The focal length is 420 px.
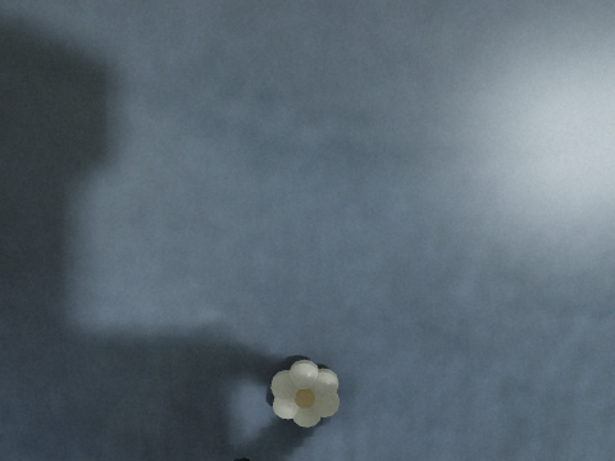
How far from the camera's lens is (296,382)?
11.6cm

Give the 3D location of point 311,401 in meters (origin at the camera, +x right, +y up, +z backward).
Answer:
(0.002, -0.047, -0.116)

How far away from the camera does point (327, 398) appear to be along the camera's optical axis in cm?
11.7

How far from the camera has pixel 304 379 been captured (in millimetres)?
115

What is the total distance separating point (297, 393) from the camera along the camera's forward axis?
117mm

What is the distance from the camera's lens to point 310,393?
0.381 ft

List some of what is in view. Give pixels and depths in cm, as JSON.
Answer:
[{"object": "cream charm", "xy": [291, 388], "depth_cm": 11.7}]

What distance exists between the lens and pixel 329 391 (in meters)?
0.116

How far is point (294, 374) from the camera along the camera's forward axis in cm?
11.6

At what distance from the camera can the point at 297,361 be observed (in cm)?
11.8

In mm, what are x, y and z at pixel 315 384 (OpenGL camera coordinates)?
(3, -43, -116)
